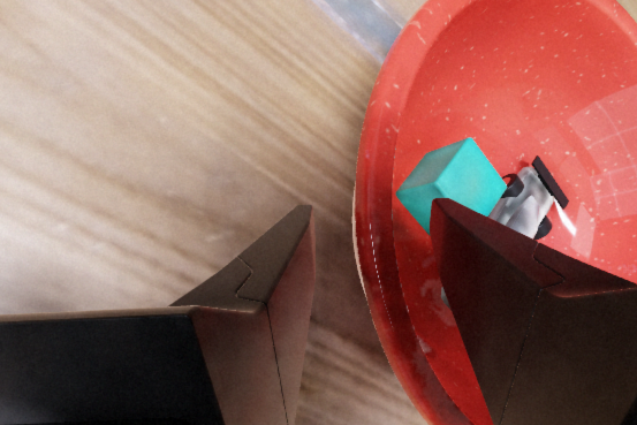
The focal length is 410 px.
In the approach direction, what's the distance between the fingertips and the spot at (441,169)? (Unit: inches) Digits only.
1.4
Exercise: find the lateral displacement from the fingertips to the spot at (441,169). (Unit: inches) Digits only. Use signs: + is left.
-1.1
